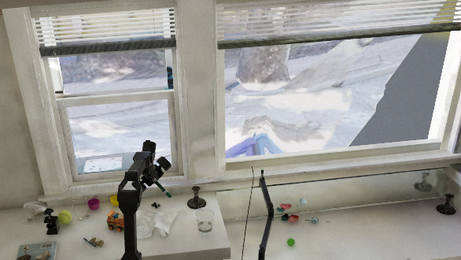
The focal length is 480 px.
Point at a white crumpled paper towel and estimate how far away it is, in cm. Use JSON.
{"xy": [141, 223], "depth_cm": 220.9}
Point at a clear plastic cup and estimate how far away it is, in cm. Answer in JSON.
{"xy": [203, 223], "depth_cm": 206.4}
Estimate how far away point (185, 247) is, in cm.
206.3
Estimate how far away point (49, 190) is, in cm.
233.9
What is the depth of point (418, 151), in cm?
252.0
